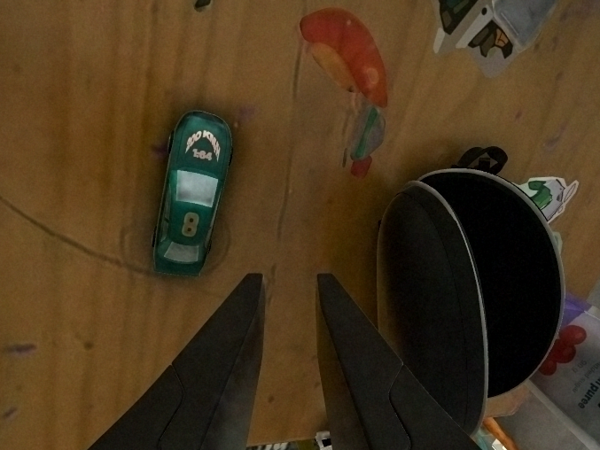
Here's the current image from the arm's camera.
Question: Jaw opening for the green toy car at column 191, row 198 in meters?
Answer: About 0.02 m

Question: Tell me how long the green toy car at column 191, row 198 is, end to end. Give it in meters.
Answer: About 0.07 m

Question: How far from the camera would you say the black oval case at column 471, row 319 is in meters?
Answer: About 0.14 m

